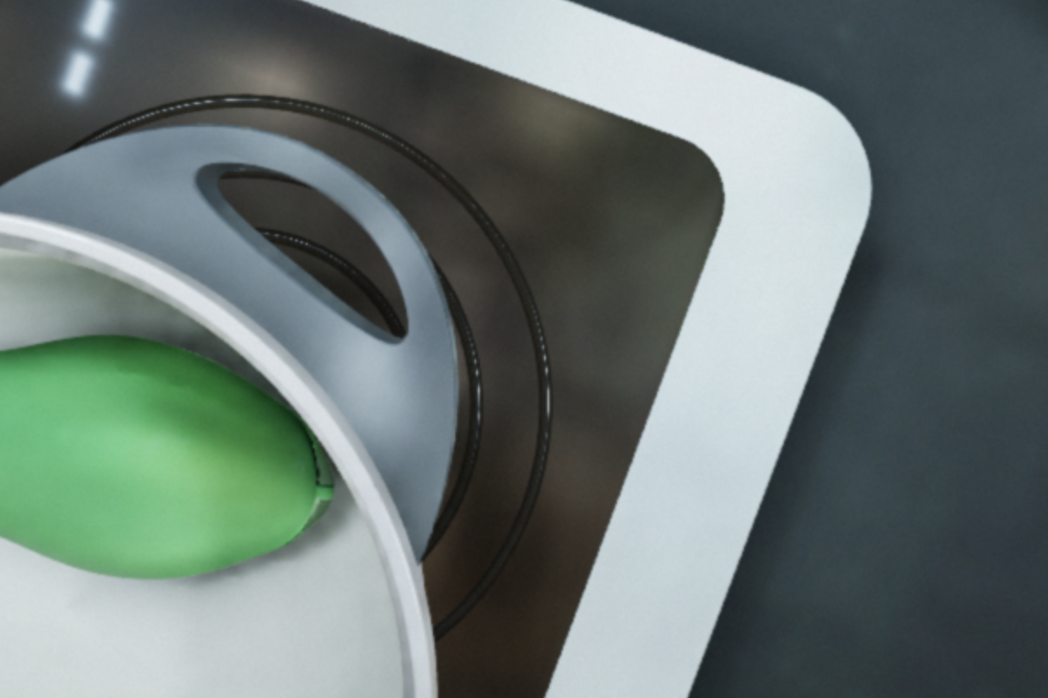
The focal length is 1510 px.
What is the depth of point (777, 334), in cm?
22.3
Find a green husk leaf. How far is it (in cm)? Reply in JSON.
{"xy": [113, 441], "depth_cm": 20.8}
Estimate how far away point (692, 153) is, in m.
0.22
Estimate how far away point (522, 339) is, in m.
0.22
